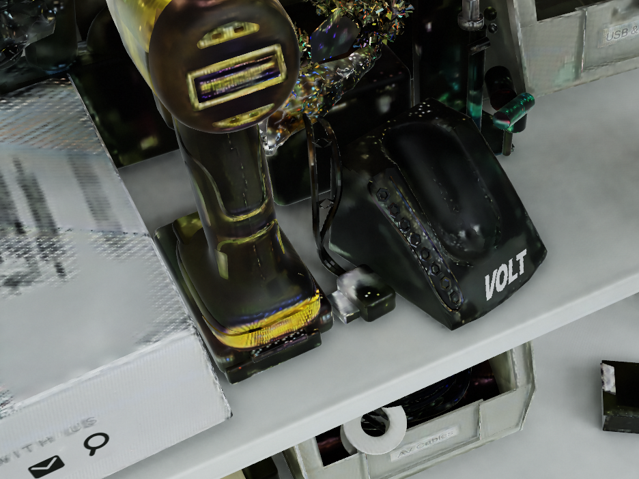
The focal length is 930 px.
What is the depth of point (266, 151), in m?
0.521
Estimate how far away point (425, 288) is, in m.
0.506
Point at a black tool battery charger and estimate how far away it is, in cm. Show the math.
Pixel: (421, 224)
Edge pixels: (370, 131), (481, 317)
Span in the image = sqrt((481 - 370)^2 + (317 - 131)^2) = 217 px
Actual span: about 11.9 cm
Depth = focal length * actual span / span in the image = 930 * 11.9 / 217 = 51.0 cm
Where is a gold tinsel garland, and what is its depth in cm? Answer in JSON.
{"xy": [366, 8], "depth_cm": 50.2}
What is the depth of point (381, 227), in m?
0.501
